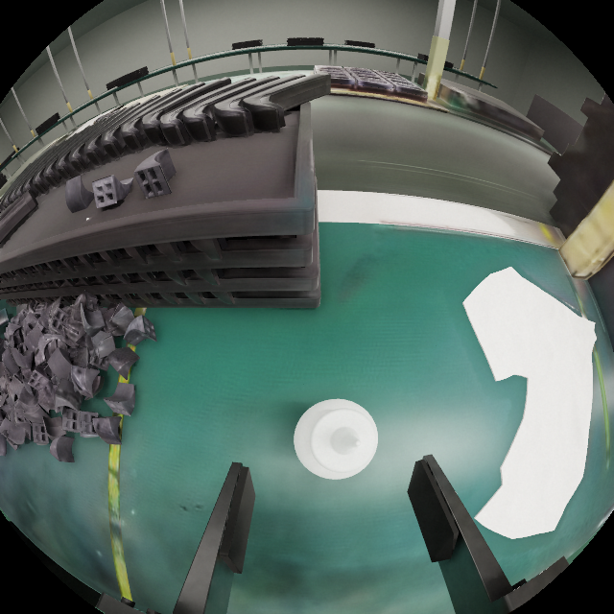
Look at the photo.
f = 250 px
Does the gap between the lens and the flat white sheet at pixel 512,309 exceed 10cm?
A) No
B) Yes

B)

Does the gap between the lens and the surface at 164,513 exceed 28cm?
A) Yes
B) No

B)

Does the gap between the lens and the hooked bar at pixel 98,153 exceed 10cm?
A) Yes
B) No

A)

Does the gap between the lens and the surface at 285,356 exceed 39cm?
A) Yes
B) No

B)

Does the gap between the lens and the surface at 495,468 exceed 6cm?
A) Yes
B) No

A)

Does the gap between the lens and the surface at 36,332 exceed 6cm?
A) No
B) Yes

B)

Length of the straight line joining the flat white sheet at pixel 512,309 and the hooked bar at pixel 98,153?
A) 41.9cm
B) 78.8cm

A)

